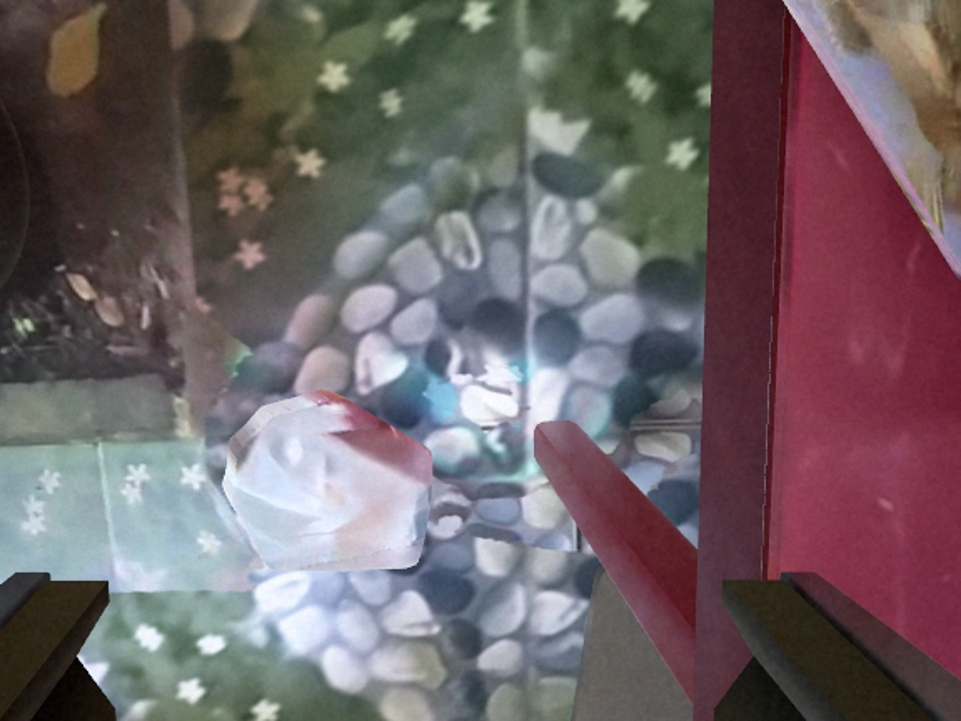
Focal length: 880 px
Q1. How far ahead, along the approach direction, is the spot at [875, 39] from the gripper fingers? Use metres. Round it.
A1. 0.08 m

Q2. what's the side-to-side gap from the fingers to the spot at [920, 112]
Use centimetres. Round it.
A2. 11 cm right

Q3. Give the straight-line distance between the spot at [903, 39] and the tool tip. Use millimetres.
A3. 162 mm

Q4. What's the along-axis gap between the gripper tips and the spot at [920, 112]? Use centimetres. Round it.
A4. 8 cm

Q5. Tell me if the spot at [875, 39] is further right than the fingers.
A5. Yep

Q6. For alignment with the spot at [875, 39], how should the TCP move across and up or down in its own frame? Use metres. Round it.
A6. 0.10 m right, 0.09 m up

